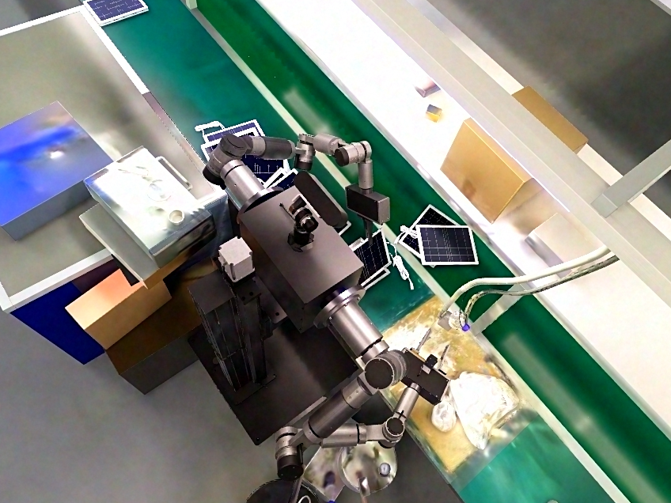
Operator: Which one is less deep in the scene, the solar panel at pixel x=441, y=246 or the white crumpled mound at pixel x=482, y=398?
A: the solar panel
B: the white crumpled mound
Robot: B
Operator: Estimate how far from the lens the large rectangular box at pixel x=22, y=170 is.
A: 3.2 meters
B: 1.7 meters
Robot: B
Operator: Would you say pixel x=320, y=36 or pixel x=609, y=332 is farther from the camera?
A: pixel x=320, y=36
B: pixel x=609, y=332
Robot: A
